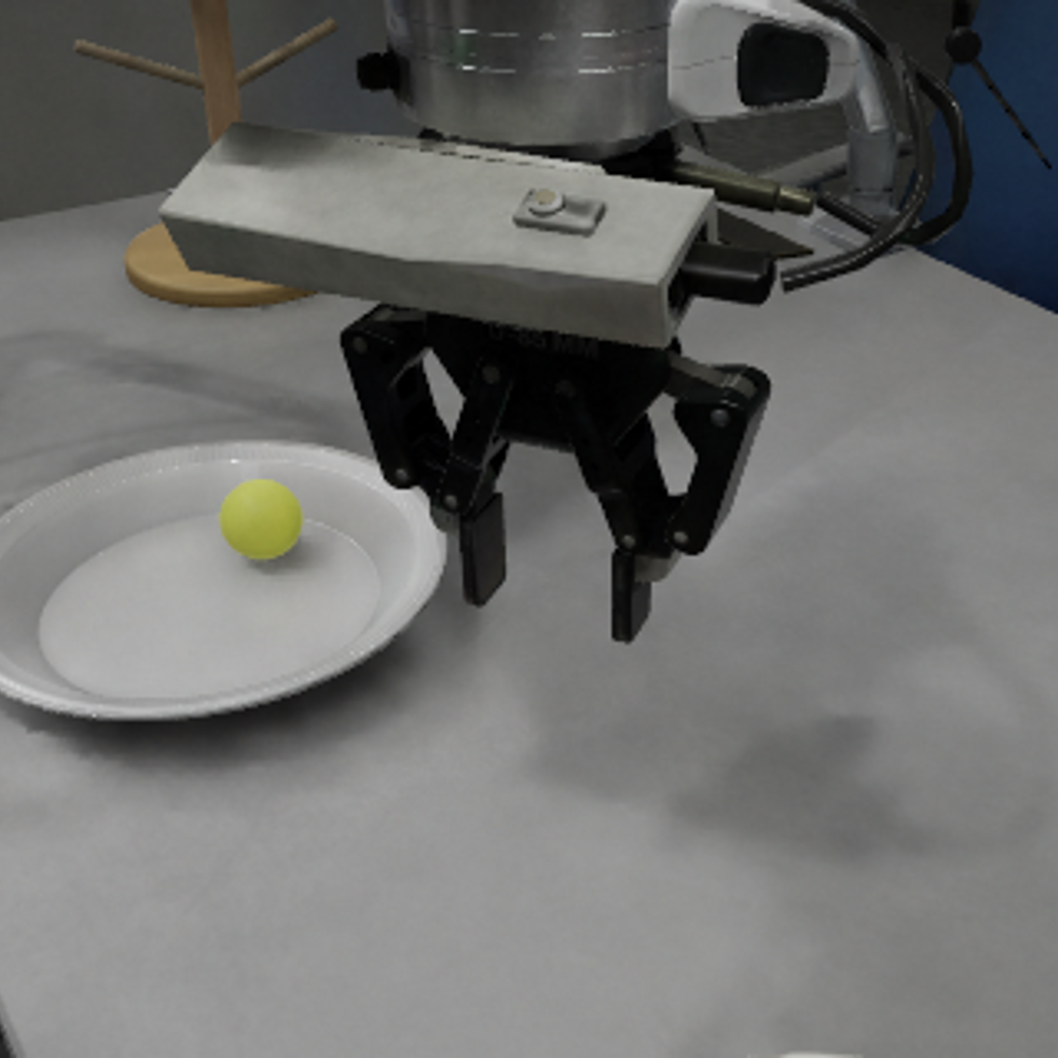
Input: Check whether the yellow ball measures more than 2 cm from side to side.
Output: Yes.
